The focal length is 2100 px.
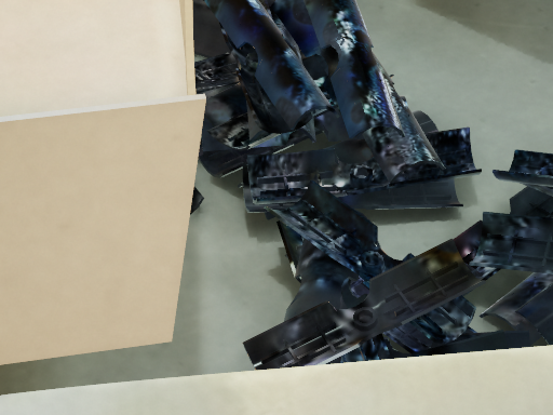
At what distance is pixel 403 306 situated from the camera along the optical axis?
103.3cm

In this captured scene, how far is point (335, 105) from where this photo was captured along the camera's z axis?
117.2 centimetres

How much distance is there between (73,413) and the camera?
867 mm

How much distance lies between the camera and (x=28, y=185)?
2.939 ft

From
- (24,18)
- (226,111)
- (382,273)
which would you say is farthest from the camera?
(226,111)

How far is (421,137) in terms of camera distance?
1142 millimetres

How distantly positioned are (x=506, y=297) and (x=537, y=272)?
2.6cm

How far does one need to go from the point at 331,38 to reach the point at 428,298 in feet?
0.63

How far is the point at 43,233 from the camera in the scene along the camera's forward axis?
3.005 feet

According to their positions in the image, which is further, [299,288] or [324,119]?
[324,119]

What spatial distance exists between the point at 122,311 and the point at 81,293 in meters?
0.02

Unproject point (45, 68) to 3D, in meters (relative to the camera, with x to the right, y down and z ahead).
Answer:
(-0.100, -0.060, 0.913)

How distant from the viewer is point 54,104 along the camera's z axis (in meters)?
0.89

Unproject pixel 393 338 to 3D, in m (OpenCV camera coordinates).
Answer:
(0.060, 0.067, 1.073)

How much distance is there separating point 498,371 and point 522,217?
8.88 inches

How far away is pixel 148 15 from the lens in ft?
3.09

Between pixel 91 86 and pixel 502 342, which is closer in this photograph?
pixel 91 86
